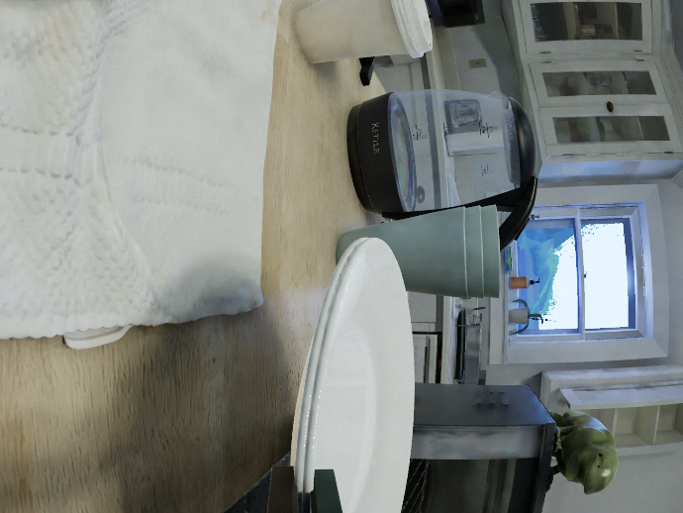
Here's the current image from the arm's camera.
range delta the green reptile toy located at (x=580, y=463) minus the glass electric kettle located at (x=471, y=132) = -18cm.
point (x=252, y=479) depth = 24cm.
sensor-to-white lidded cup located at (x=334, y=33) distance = 32cm.
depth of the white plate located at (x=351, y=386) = 17cm.
